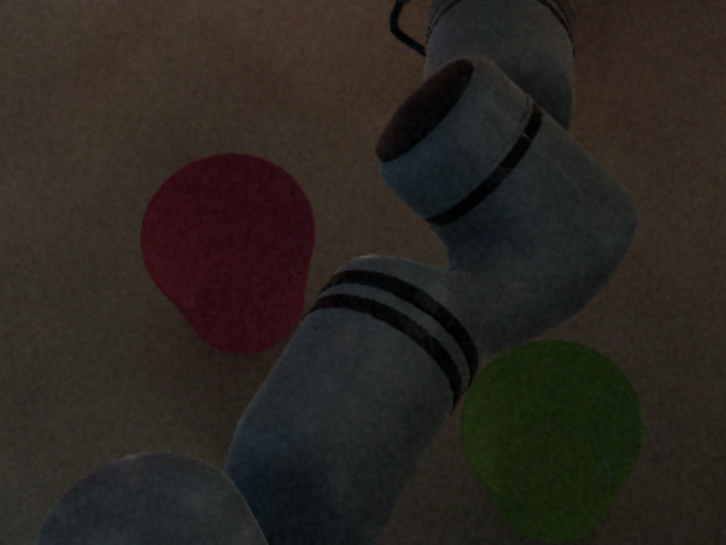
Q: Is the breadth of the crimson cup @ 238,284 smaller than 0.04 m?
A: no
